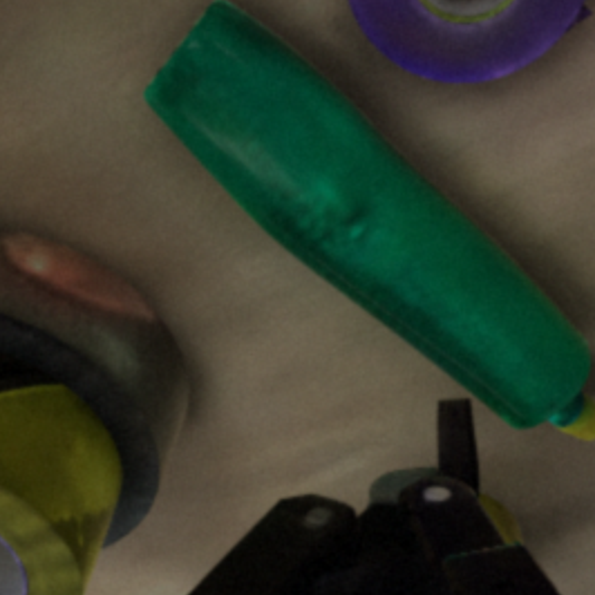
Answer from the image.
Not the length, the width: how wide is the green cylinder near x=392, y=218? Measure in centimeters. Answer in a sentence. The breadth of the green cylinder near x=392, y=218 is about 5.0 centimeters.
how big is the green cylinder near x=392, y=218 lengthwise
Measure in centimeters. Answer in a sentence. At full length, the green cylinder near x=392, y=218 measures close to 20.0 centimeters.
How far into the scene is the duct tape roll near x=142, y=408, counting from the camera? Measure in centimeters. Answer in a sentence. The image puts the duct tape roll near x=142, y=408 at a depth of 28.4 centimeters.
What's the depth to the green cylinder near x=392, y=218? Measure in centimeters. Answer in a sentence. From the viewpoint of this photo, the green cylinder near x=392, y=218 is 25.5 centimeters away.
